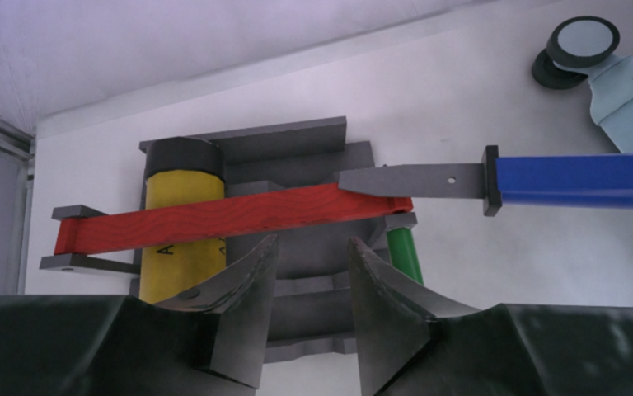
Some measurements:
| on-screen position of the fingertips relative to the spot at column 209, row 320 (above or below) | above |
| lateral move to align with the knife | right by 10.0 cm |
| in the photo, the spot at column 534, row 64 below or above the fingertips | above |
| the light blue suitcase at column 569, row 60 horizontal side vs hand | right |
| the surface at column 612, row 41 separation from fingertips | 36.1 cm |
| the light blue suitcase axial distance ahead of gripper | 20.6 cm |
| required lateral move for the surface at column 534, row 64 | right |
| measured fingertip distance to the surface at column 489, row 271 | 19.8 cm |
